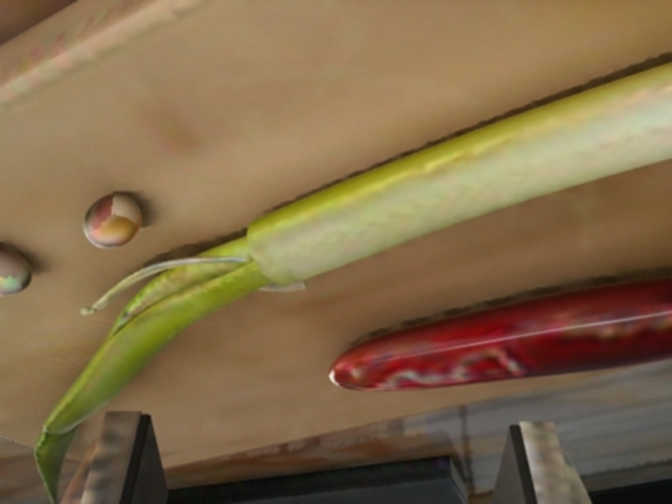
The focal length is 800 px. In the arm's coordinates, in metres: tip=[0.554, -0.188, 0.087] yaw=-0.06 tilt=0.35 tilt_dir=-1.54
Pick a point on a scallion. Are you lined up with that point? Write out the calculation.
Scallion: at (452, 192)
Spot straight below the gripper: (321, 73)
Gap right in the image ≈ 0.027 m
Gap up in the image ≈ -0.018 m
Image right, in the arm's axes = (cos(yaw), sin(yaw)) = (cos(-0.06), sin(-0.06)) = (0.998, -0.060)
Image up, in the arm's axes = (-sin(yaw), cos(yaw)) = (0.060, 0.998)
Move = gap right * image right + gap up * image up = 0.027 * (0.998, -0.060) + (-0.018) * (0.060, 0.998) = (0.026, -0.020) m
Goal = tip + move = (0.554, -0.188) + (0.026, -0.020) = (0.580, -0.208) m
Length of the move = sqrt(0.026^2 + (-0.020)^2) = 0.033 m
Lined up (within 0.02 m)? 0.033 >= 0.02, so no
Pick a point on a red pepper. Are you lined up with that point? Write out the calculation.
Red pepper: at (453, 348)
Spot straight below the gripper: (321, 73)
Gap right in the image ≈ 0.038 m
Gap up in the image ≈ -0.102 m
Image right, in the arm's axes = (cos(yaw), sin(yaw)) = (cos(-0.06), sin(-0.06)) = (0.998, -0.060)
Image up, in the arm's axes = (-sin(yaw), cos(yaw)) = (0.060, 0.998)
Move = gap right * image right + gap up * image up = 0.038 * (0.998, -0.060) + (-0.102) * (0.060, 0.998) = (0.032, -0.104) m
Goal = tip + move = (0.554, -0.188) + (0.032, -0.104) = (0.586, -0.292) m
Length of the move = sqrt(0.032^2 + (-0.104)^2) = 0.109 m
Lined up (within 0.02 m)? 0.109 >= 0.02, so no
